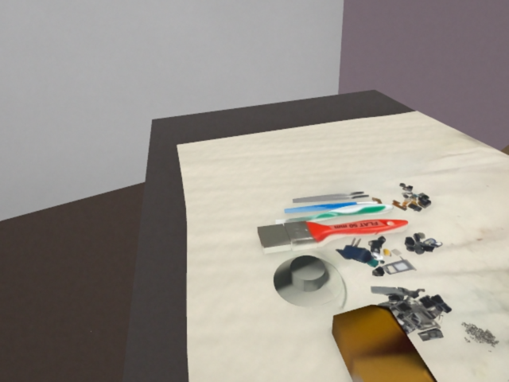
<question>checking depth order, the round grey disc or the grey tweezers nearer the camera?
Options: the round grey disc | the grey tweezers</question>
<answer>the round grey disc</answer>
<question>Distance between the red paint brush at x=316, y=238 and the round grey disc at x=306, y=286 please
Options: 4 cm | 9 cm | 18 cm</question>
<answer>9 cm</answer>
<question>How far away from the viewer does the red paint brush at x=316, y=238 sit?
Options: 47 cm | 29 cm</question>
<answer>47 cm</answer>
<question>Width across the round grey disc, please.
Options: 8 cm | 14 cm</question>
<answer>8 cm</answer>
